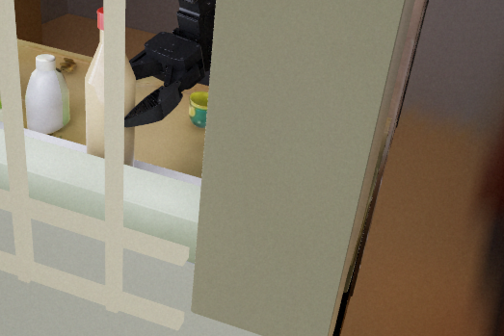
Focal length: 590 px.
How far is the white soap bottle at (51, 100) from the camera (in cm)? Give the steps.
Physical span ≈ 8.5 cm
Edges: (25, 102), (69, 100)
Apparent span = √((69 − 25)² + (102 − 100)²) = 44 px
Distance from the camera = focal length × physical span / apparent span = 590 × 8.5 / 44 = 114.0 cm
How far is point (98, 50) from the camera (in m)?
0.739
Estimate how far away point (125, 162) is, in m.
0.803
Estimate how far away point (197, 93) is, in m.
1.290
